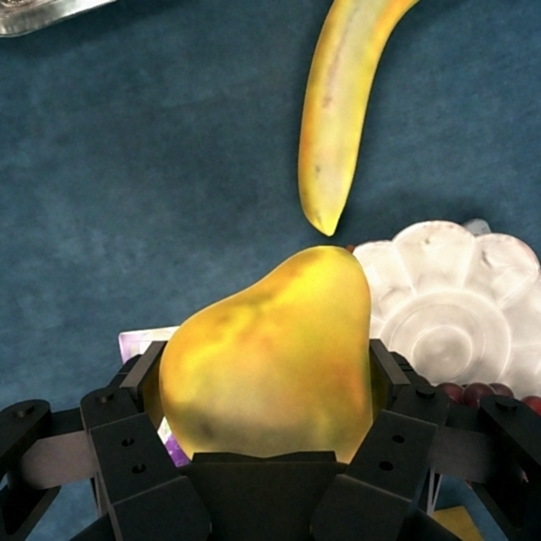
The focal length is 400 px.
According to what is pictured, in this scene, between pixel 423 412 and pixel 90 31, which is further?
pixel 90 31

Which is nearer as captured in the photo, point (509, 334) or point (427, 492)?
point (427, 492)

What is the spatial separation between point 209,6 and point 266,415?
24.3cm

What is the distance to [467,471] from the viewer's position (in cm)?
10.2

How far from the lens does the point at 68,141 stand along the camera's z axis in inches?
10.16

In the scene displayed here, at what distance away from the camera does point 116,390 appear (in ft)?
0.362

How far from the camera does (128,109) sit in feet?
0.834

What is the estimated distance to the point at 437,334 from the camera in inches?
10.21

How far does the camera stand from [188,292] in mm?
284

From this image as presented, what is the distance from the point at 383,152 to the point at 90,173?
0.193 meters

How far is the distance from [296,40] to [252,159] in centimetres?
7.6

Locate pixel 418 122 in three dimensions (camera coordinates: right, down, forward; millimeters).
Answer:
(96, -96, 260)

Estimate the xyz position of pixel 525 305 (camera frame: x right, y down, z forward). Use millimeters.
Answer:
(164, 23, 258)

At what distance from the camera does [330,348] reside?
12.0 centimetres

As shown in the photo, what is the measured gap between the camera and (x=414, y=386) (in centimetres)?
11.1

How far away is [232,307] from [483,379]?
215 millimetres

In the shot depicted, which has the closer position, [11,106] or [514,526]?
[514,526]
